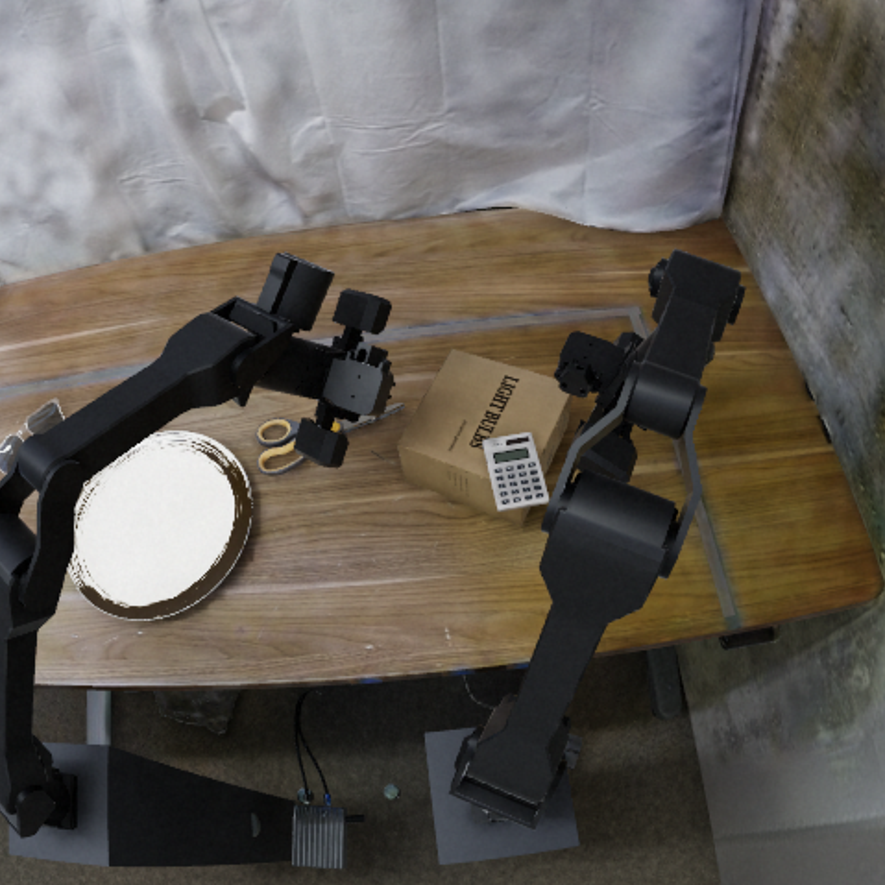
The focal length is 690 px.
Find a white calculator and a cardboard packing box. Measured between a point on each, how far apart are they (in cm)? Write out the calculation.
White calculator: pixel (514, 462), depth ≈ 72.7 cm
Cardboard packing box: pixel (494, 392), depth ≈ 78.5 cm
Gap in the image plane ≈ 8.1 cm
Depth gap = 78.5 - 72.7 = 5.8 cm
Straight-line distance = √(gap in the image plane² + depth gap²) = √(8.1² + 5.8²) = 10.0 cm
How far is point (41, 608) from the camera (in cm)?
44.3
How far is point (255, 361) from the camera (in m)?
0.563
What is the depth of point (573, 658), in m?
0.444
